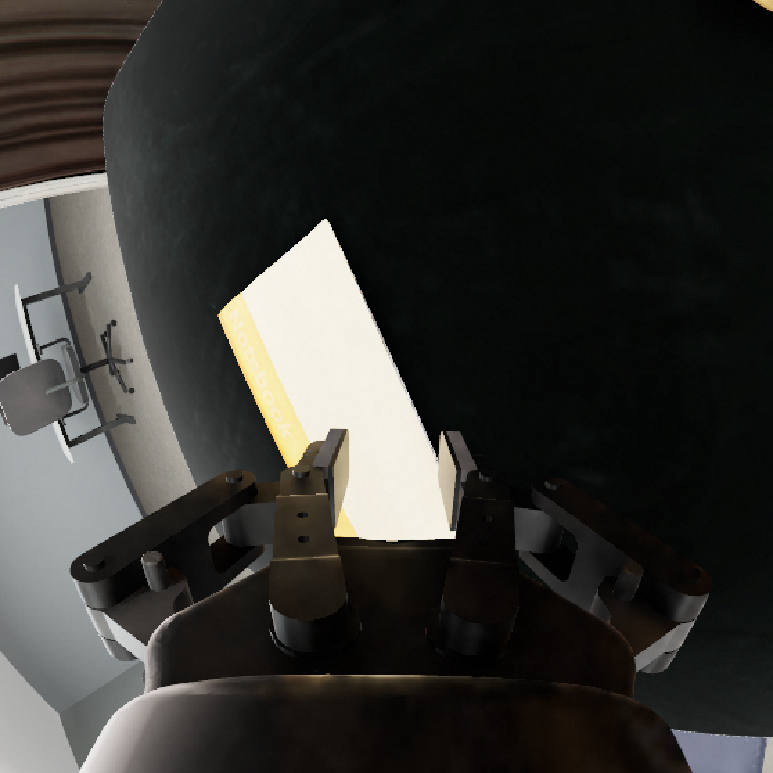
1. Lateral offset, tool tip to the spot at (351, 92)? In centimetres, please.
2.3 centimeters to the left
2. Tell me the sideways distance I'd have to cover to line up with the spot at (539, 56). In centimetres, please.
6.0 centimeters to the right
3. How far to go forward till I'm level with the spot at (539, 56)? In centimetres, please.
1.3 centimeters
